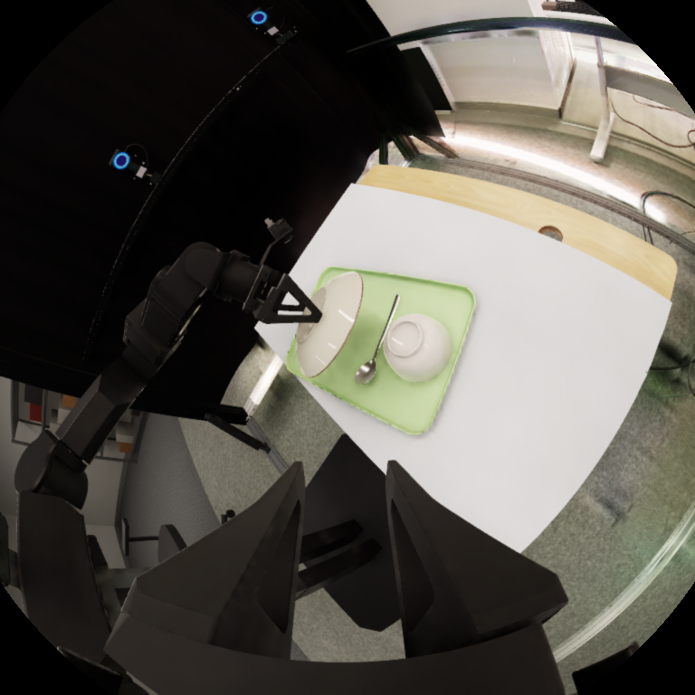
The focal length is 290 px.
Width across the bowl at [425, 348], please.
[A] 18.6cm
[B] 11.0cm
[B]
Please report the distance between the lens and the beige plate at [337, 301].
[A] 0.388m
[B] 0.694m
[A]
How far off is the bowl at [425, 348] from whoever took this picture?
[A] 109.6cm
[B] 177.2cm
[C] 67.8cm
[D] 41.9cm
[D]
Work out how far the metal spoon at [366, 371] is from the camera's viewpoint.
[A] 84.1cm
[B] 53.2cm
[B]
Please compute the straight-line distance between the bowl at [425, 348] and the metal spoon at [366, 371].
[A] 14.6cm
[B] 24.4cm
[A]
